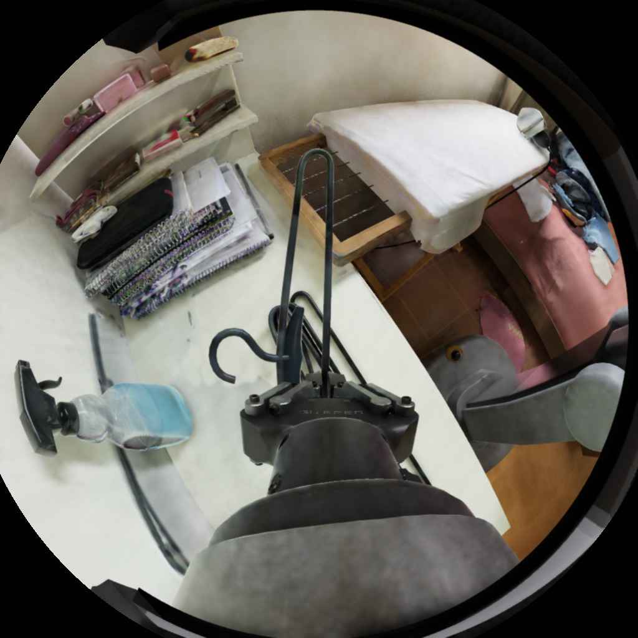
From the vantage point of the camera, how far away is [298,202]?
213mm

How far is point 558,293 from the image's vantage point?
71.1 cm

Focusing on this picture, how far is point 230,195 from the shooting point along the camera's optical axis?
1.253 feet

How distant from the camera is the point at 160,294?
1.168ft

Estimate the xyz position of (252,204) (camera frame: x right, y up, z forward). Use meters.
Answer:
(-0.120, 0.207, 0.395)

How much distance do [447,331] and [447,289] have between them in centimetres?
21.9

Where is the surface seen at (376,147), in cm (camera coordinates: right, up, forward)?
(10.4, 31.4, 36.2)

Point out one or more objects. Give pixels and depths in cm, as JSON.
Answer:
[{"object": "clear spray bottle", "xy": [99, 420], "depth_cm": 15.3}, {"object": "black pouch", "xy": [118, 232], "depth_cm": 26.5}, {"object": "black plastic hanger", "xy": [290, 367], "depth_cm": 20.9}]

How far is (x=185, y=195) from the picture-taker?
317 mm

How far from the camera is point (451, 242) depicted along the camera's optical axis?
38.8cm

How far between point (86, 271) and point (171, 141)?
0.268 m

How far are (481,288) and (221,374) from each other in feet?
4.417

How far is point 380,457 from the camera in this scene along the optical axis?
0.066 meters

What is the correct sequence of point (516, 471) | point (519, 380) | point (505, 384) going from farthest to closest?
point (516, 471), point (505, 384), point (519, 380)

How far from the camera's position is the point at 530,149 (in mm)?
403

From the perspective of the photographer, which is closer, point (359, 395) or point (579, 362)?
point (359, 395)

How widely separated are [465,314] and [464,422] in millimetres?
634

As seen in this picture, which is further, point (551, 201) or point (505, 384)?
point (551, 201)
